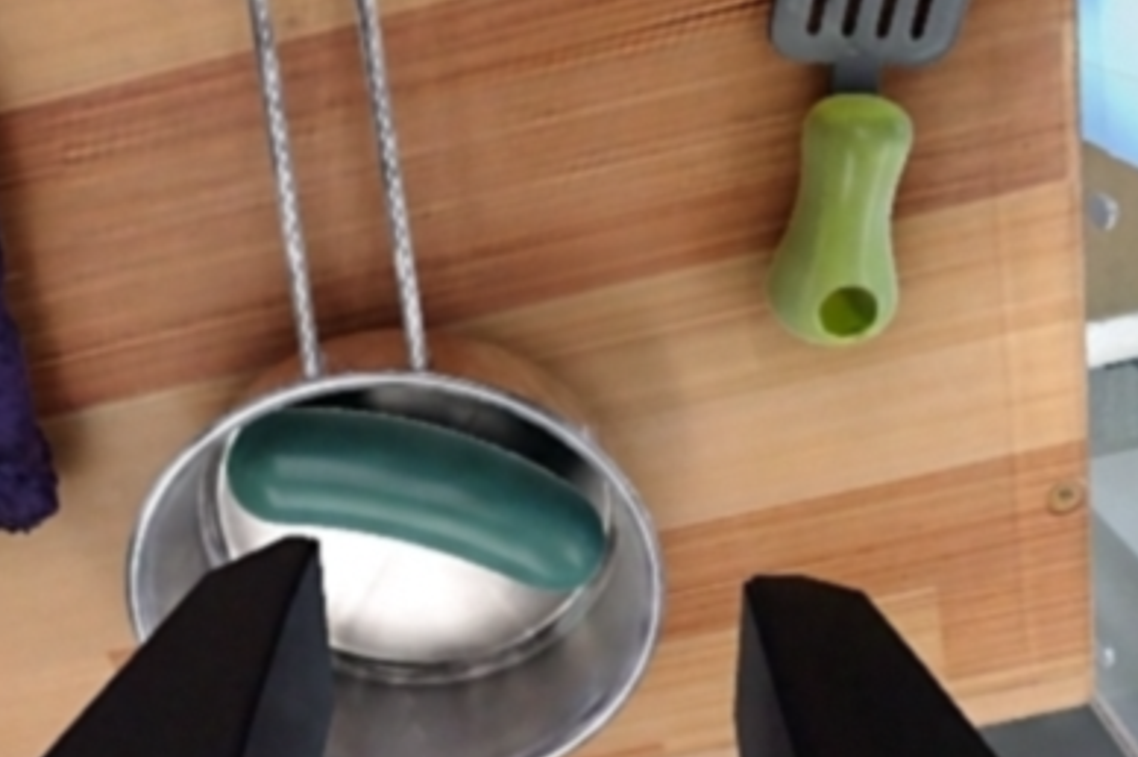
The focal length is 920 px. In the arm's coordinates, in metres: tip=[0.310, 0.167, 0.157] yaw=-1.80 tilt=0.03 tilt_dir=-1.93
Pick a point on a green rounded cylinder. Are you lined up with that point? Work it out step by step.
Green rounded cylinder: at (409, 500)
Spot straight below the gripper: (523, 307)
Offset right in the picture ~ -0.022 m
Offset up in the picture ~ -0.027 m
Picture right, in the arm's axes = (cos(yaw), sin(yaw)) = (cos(-1.80), sin(-1.80)) = (-0.227, -0.974)
Picture up, in the arm's axes = (-sin(yaw), cos(yaw)) = (0.974, -0.227)
Move = offset right * picture right + offset up * picture up = -0.022 * (-0.227, -0.974) + (-0.027) * (0.974, -0.227) = (-0.021, 0.028) m
Target = tip + move = (0.310, 0.167) + (-0.021, 0.028) = (0.289, 0.195) m
Length of the move = sqrt((-0.021)**2 + 0.028**2) = 0.035 m
Lined up (within 0.02 m)? 0.035 >= 0.02, so no
